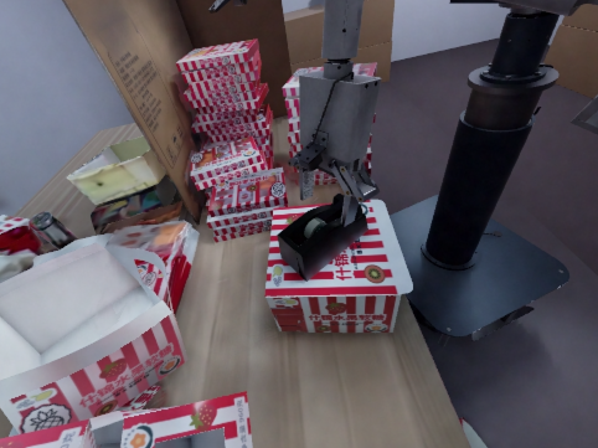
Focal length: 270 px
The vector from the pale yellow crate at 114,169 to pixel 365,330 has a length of 65.7 cm.
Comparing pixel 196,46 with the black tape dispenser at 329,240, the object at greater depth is pixel 196,46.
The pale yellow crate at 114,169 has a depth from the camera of 59.6 cm.
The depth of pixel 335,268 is 46.8 cm.
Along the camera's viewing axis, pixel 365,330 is 52.3 cm out.
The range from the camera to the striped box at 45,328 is 45.4 cm.
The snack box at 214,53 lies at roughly 67.0 cm from the camera.
